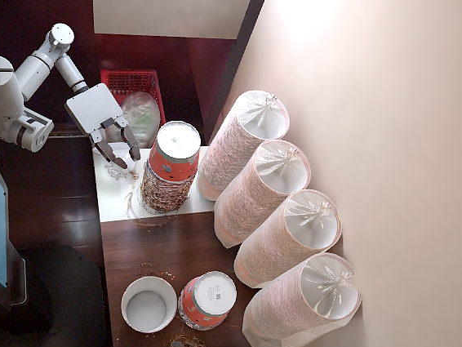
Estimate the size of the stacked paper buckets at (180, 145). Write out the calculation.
Actual size ≈ 19.5 cm
Endpoints: (164, 180), (190, 124)
Size in the image = √((190 - 164)² + (180 - 124)²) = 62 px
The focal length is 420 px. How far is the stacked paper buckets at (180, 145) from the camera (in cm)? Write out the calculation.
Depth = focal length · actual size / size in the image = 420 · 19.5 / 62 = 132.1 cm
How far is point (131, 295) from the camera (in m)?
1.35
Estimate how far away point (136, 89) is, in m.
1.96
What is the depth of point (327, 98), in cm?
113.2
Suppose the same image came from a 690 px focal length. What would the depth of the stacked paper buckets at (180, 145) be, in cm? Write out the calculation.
Depth = focal length · actual size / size in the image = 690 · 19.5 / 62 = 217.0 cm
